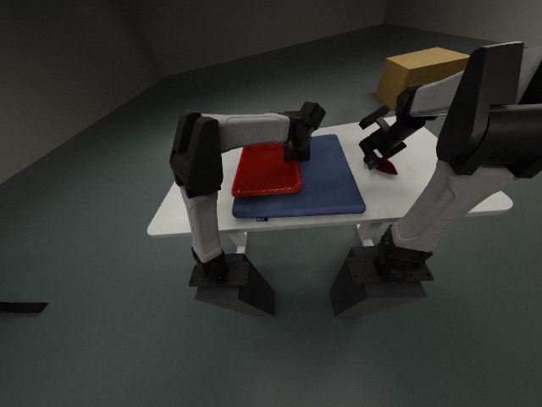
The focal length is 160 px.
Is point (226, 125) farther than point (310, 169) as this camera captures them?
No

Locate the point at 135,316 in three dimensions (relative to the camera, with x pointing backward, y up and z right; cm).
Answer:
(-113.9, -81.0, -97.4)

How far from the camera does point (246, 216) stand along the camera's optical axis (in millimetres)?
559

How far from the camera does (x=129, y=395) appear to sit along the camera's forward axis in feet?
2.90

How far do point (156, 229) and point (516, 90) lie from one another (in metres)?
0.87

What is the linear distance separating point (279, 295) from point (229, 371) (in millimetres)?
464

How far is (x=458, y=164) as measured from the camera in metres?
0.20

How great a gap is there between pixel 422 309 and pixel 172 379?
146.0cm

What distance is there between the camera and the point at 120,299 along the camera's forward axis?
1235 millimetres

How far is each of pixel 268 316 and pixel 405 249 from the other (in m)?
0.94

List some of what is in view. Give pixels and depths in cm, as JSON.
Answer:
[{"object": "blue mat", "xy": [339, 186], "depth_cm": 54.9}]

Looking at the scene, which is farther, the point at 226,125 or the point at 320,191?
the point at 320,191

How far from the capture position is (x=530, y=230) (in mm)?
1035

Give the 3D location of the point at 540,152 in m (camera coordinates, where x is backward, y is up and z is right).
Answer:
(-0.164, 0.053, 0.278)

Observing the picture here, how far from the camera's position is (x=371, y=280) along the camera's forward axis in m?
0.43

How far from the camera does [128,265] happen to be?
1415 millimetres

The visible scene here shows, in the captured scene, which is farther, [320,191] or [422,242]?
[320,191]

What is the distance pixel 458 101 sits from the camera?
0.650 ft
